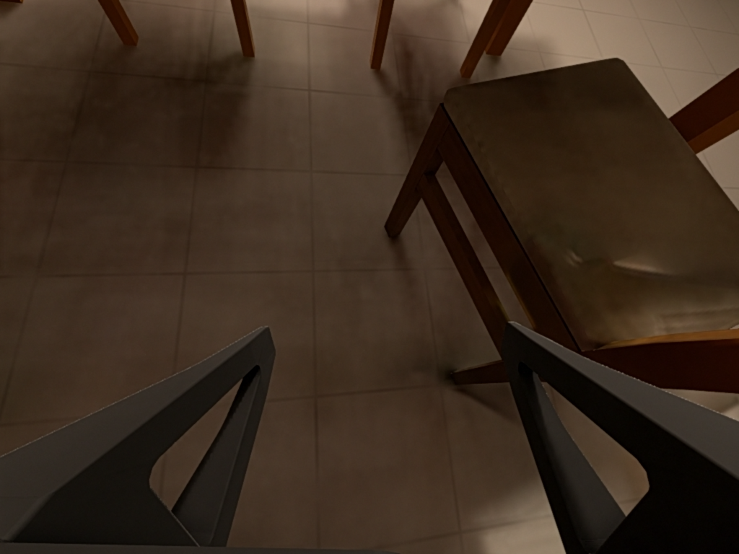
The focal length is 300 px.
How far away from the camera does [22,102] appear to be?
2.428ft

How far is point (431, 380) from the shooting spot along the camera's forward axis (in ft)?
2.291

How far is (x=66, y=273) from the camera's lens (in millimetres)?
640

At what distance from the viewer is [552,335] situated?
380mm

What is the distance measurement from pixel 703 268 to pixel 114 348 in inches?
39.02

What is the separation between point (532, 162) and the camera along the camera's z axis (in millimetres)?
392

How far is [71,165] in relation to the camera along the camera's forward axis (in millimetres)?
712

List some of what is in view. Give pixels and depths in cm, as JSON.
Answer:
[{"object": "wooden chair", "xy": [576, 190], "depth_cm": 39.1}]

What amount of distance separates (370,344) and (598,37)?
1565mm

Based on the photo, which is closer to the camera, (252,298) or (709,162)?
(252,298)

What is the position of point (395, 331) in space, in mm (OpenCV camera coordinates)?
(62, 131, 719)

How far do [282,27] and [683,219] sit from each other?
3.768 feet

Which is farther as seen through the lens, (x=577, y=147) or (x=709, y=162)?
(x=709, y=162)

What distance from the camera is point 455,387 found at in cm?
70.3

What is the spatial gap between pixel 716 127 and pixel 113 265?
1.157 m

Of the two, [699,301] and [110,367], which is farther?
[110,367]

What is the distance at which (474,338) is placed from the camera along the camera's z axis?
746 millimetres

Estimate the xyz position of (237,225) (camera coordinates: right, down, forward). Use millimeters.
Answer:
(-323, -127, 735)
